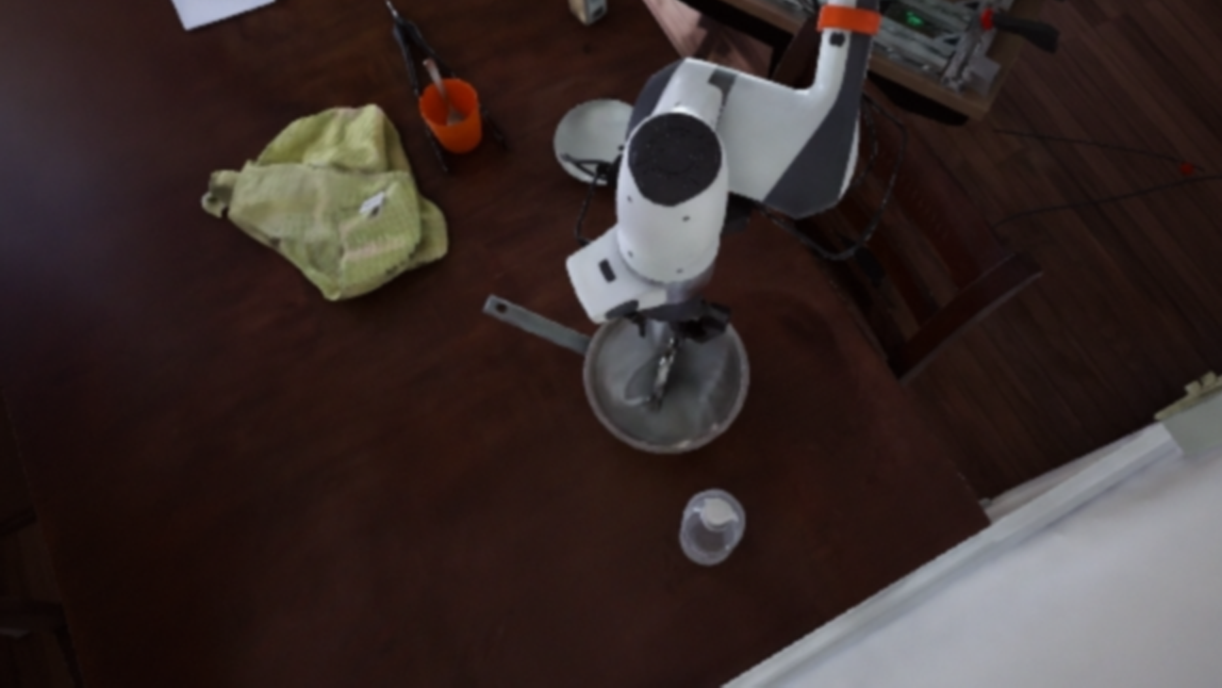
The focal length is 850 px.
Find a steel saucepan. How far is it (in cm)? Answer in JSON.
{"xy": [516, 314], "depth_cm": 100.3}
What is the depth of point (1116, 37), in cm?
227.7
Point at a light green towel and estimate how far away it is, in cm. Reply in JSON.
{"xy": [331, 199], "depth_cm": 111.3}
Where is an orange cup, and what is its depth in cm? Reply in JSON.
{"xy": [435, 109], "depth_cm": 117.5}
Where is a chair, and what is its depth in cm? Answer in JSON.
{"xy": [950, 228], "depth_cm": 100.8}
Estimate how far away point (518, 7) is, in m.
1.304
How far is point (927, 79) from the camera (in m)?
1.257
